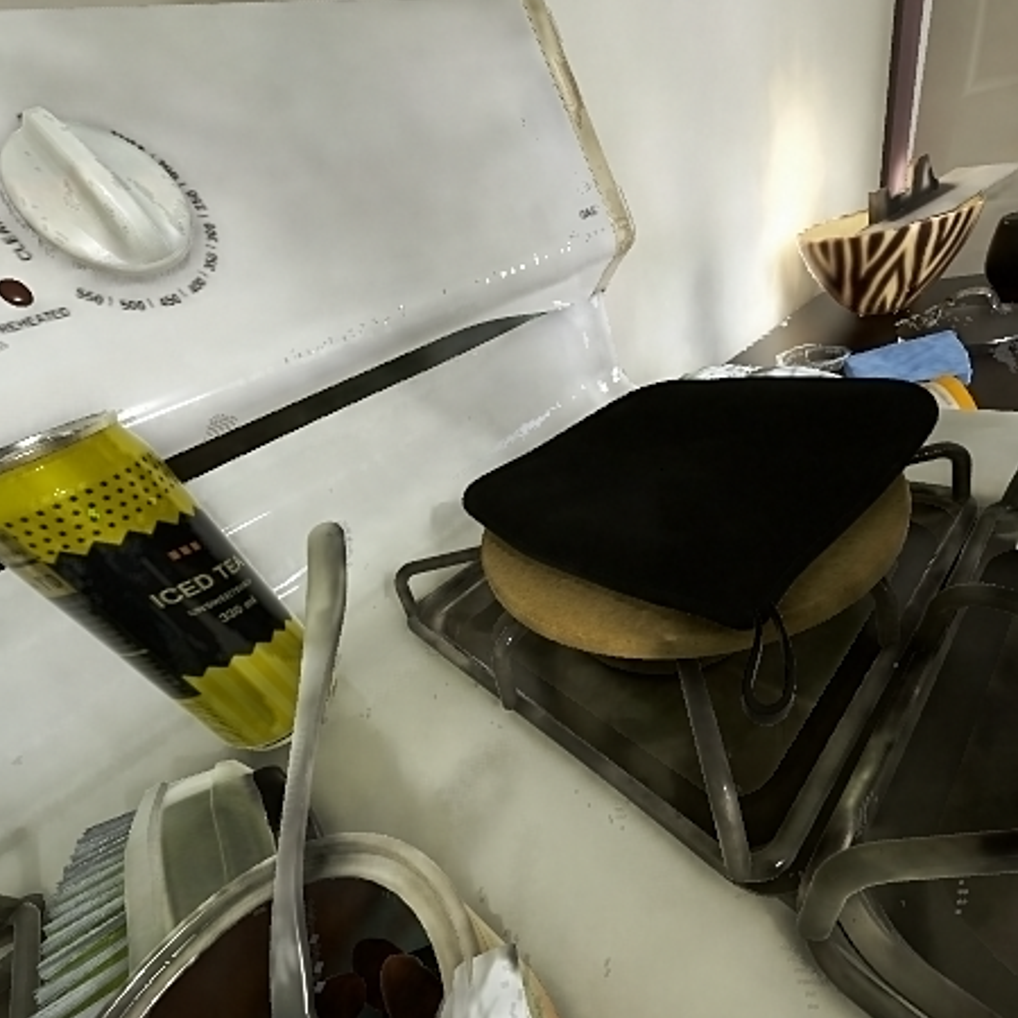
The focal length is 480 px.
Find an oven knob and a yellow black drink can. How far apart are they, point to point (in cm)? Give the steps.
Oven knob: pixel (134, 206), depth ≈ 18.1 cm
Yellow black drink can: pixel (71, 537), depth ≈ 15.4 cm
Difference across the image ≈ 12.5 cm
Depth difference = 18.1 - 15.4 = 2.7 cm
Straight-line distance = √(difference across the image² + depth difference²) = √(12.5² + 2.7²) = 12.8 cm
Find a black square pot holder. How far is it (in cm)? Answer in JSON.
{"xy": [718, 505], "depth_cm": 18.2}
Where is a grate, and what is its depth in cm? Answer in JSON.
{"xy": [894, 858], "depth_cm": 10.1}
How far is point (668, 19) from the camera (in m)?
0.660
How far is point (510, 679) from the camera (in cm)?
19.4
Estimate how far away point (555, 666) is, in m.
0.247
